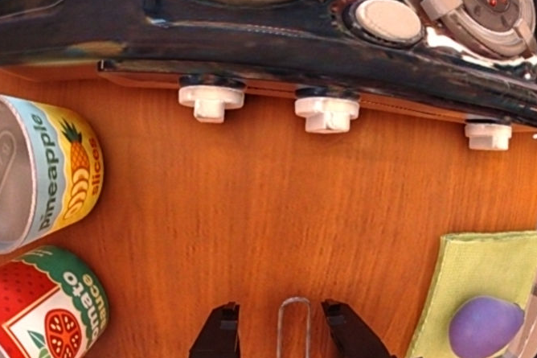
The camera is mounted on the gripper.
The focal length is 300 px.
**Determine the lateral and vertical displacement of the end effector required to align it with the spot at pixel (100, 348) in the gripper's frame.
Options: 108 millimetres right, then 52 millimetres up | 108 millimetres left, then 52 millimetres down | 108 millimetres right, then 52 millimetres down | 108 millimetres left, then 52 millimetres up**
108 millimetres left, then 52 millimetres down

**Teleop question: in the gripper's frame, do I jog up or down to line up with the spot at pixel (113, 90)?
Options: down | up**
up

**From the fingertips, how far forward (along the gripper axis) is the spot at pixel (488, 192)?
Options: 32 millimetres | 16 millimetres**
32 millimetres

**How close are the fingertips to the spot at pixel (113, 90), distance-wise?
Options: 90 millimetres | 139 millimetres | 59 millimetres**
139 millimetres

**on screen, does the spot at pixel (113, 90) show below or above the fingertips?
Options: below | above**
above

